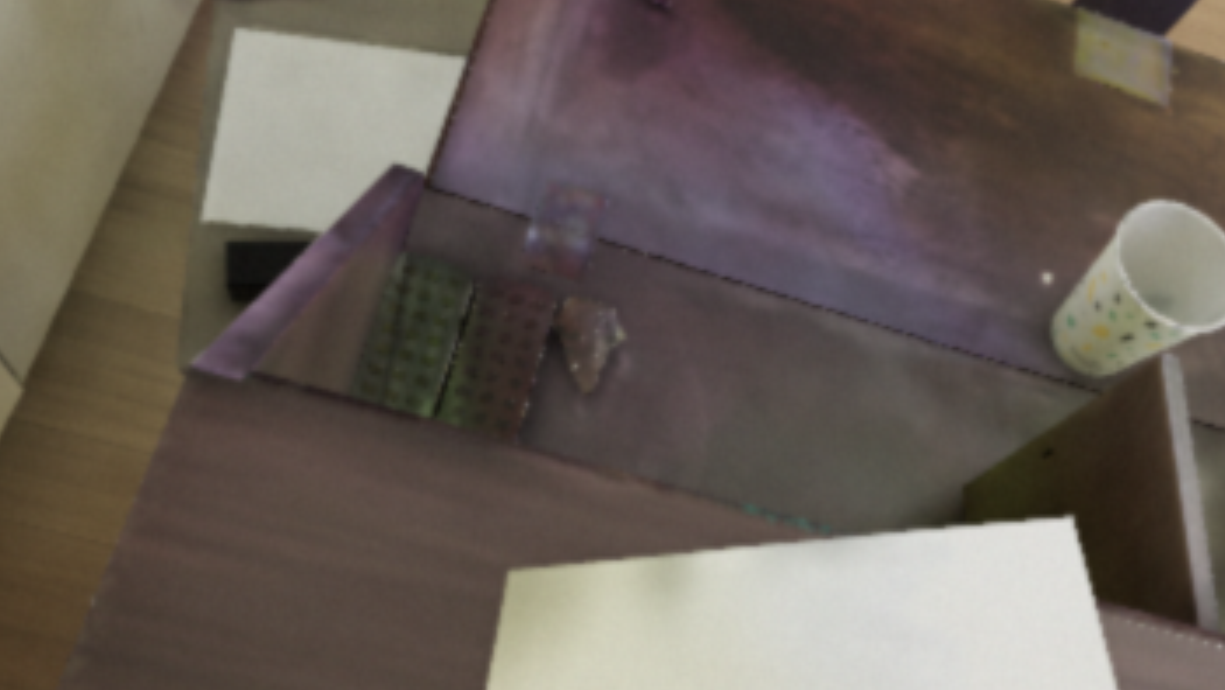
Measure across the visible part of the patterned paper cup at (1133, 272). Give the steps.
Real size ≈ 7.9 cm
Edges: (1116, 232), (1166, 346)
Size in the image = √((1166 - 1116)² + (346 - 232)²) = 124 px
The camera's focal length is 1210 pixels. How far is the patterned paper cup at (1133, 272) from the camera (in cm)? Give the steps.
Distance = focal length × real size / size in the image = 1210 × 7.9 / 124 = 77.1 cm
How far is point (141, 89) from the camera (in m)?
1.51
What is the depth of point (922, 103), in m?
0.88
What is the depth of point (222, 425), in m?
0.43
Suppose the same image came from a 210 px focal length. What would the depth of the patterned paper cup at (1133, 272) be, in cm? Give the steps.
Distance = focal length × real size / size in the image = 210 × 7.9 / 124 = 13.4 cm
